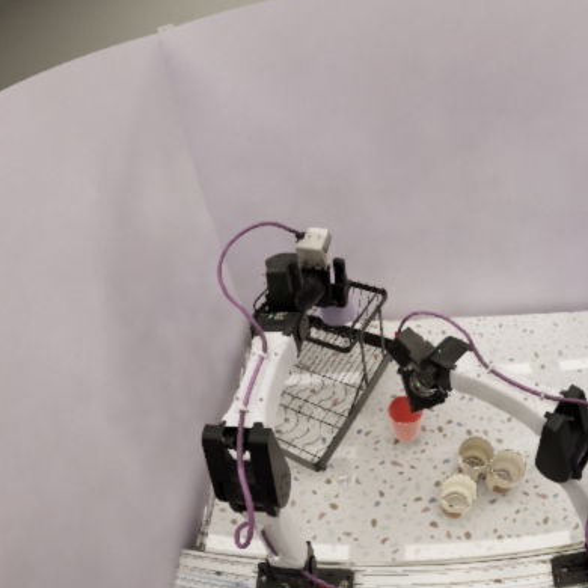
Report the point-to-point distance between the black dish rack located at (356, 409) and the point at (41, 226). 77.0 cm
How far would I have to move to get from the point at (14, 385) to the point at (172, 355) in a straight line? 44.1 cm
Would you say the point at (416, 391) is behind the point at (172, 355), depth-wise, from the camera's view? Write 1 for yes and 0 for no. 0
